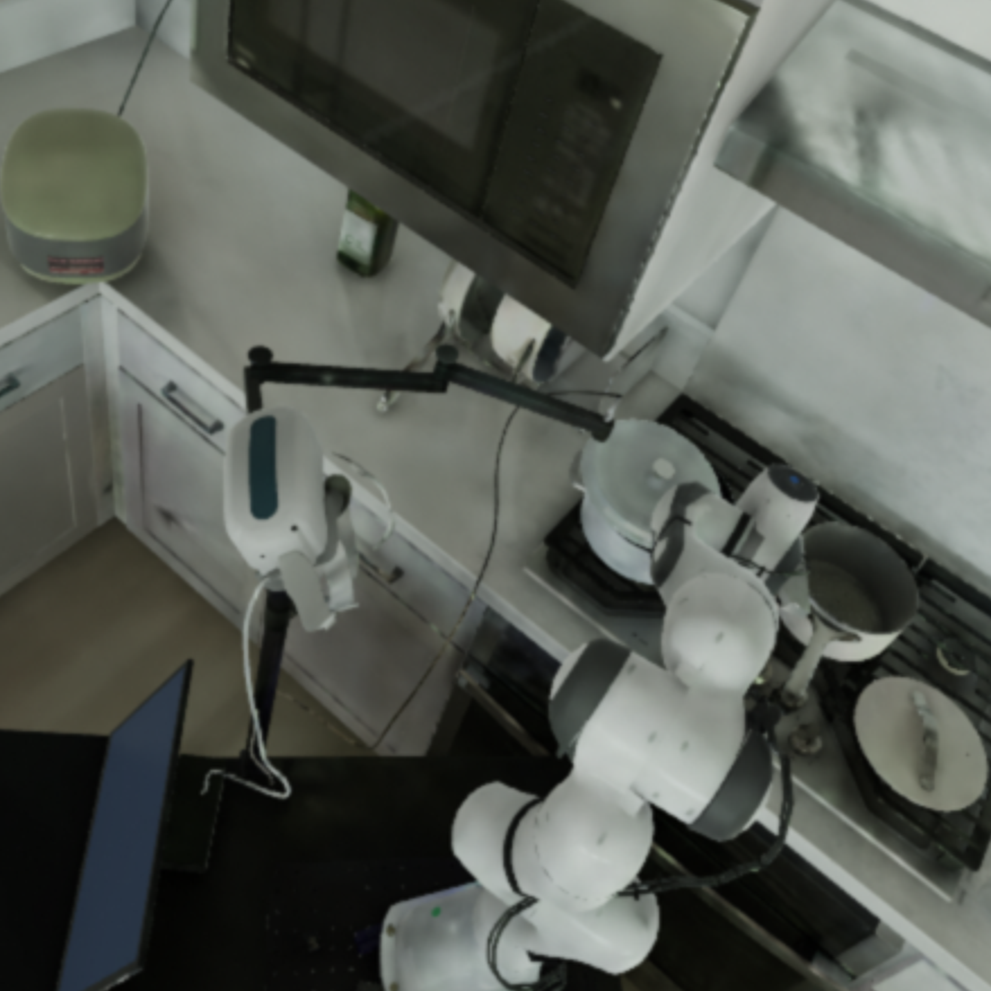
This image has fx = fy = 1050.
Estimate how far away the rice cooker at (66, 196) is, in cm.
175.9
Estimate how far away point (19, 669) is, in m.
2.370
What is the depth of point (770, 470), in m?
1.345
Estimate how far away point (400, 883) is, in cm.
150.6
